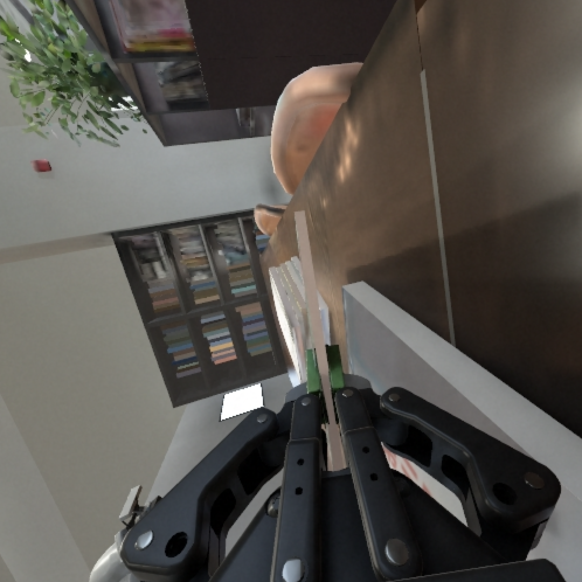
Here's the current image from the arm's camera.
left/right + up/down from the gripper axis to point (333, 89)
It's 2.4 cm right and 17.8 cm up in the gripper's frame.
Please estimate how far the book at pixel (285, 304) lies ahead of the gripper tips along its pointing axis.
Still 40.3 cm.
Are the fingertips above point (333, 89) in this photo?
No.
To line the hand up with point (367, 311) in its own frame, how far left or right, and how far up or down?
To center point (367, 311) on the tool axis, the gripper moves 5.3 cm right and 2.4 cm down.
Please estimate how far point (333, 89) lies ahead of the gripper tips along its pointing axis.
Still 20.3 cm.
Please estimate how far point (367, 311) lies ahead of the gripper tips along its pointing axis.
Still 11.1 cm.
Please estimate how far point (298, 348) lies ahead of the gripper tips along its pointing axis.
Still 34.8 cm.
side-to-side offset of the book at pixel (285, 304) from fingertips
My estimate is 5.4 cm left.
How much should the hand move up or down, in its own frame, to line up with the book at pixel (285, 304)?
You'd move 14.8 cm down.
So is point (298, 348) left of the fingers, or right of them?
left
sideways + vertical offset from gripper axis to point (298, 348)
To line the gripper up with point (298, 348) in its own frame, it should move 2.9 cm left and 22.7 cm down.
